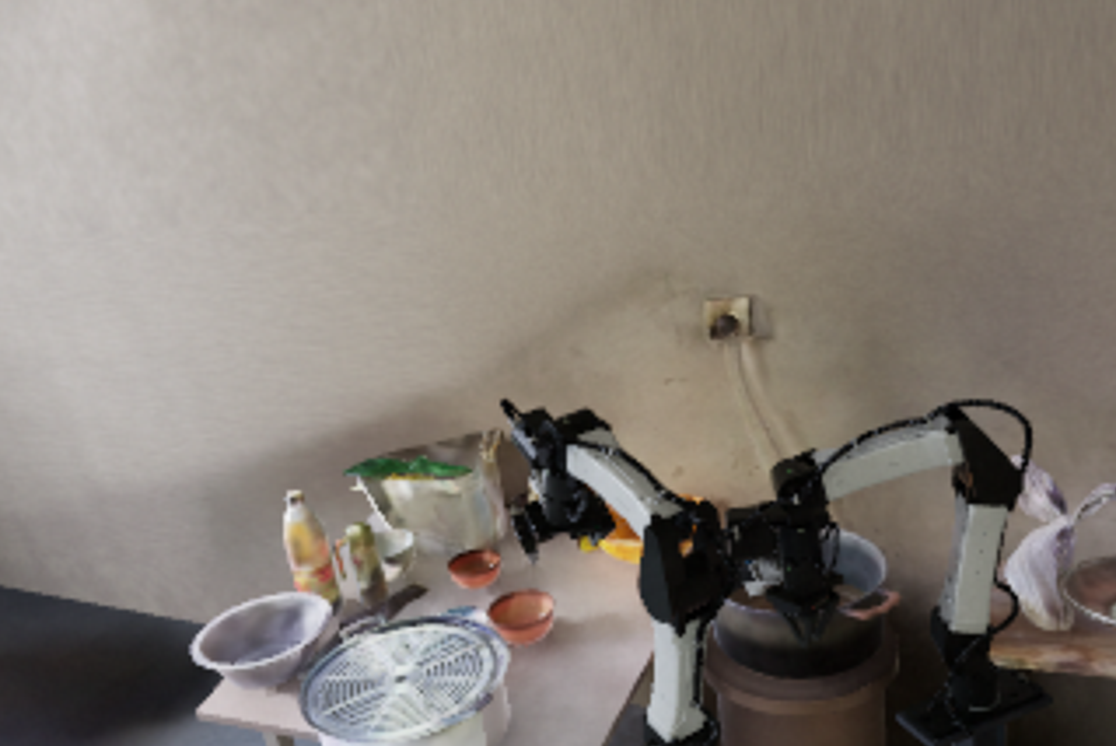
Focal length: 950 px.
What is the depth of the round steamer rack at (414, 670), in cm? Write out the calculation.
True size ≈ 29.6 cm
Edges: (308, 705), (492, 659)
Size in pixels = √((492 − 308)² + (705 − 659)²) = 190 px
Depth = focal length × true size ÷ size in pixels = 950 × 29.6 ÷ 190 = 148.0 cm
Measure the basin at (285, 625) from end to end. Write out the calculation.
True size ≈ 24.2 cm
Edges: (199, 664), (328, 621)
Size in pixels = √((328 − 199)² + (664 − 621)²) = 136 px
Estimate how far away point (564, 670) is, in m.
1.644
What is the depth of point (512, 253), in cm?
205.0
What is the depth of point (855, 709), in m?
1.616
